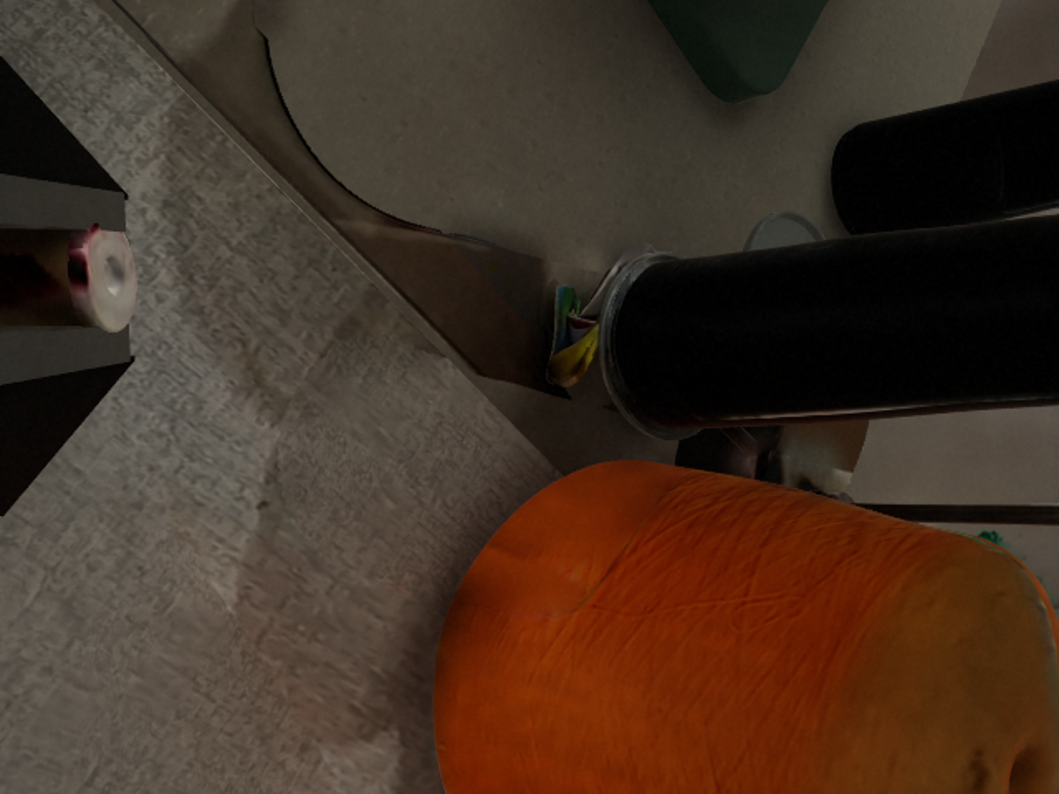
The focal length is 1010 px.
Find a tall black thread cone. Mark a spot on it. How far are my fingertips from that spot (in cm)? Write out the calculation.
Where the fingertips would meet: at (41, 277), depth ~ 15.8 cm
Tall black thread cone: at (800, 354), depth ~ 34.6 cm
Ahead = object depth - fingertip depth = 34.6 - 15.8 = 18.8 cm
Right of the fingertips ~ 16.9 cm
Down from the fingertips ~ 0.4 cm
Total distance = sqrt(ahead**2 + right**2 + down**2) = sqrt(18.8**2 + 16.9**2 + 0.4**2) = 25.3 cm
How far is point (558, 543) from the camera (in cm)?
33.7
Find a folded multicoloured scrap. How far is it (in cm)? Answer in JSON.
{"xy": [579, 356], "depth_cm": 40.8}
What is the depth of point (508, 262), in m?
0.426
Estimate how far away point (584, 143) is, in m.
0.459
